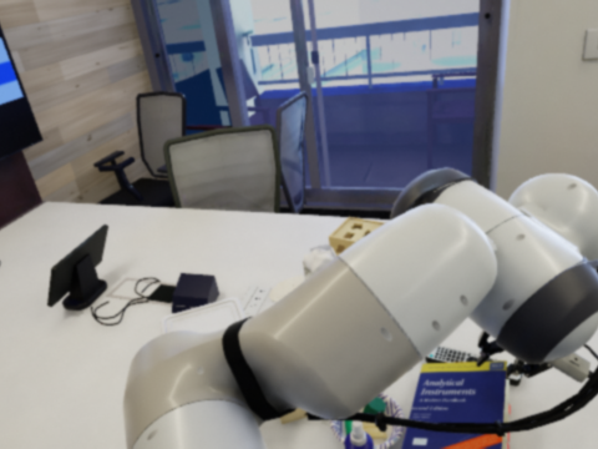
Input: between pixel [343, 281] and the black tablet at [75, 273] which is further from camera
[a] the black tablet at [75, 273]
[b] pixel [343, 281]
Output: a
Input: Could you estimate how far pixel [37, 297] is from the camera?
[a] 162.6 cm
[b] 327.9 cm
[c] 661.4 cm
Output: a
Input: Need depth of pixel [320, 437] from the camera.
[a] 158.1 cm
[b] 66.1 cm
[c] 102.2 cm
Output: c
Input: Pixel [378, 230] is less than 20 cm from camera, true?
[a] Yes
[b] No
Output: b
